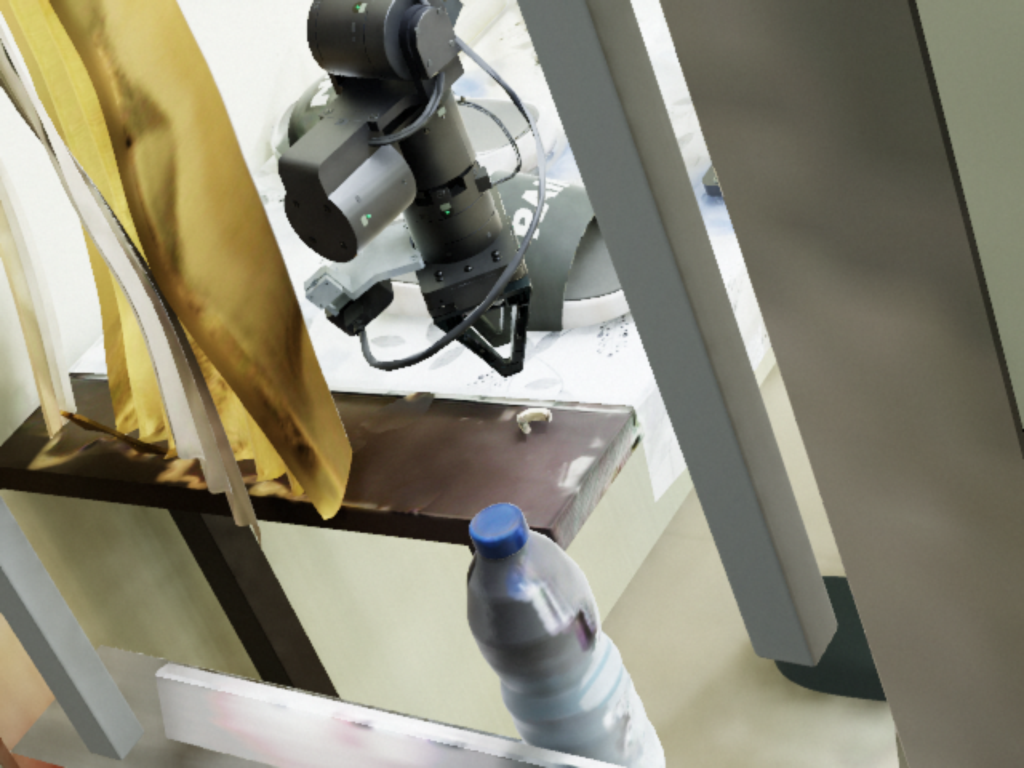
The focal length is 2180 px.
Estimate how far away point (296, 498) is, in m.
1.511
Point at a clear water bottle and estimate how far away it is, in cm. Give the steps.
Position in the image: (548, 684)
Edges: (501, 690), (610, 640)
Span in pixels = √((610 − 501)² + (690 − 640)²) = 120 px
Physical span ≈ 7.8 cm
Depth = focal length × physical span ÷ span in pixels = 2180 × 7.8 ÷ 120 = 141.7 cm
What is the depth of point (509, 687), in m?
1.400
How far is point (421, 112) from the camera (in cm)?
132.6
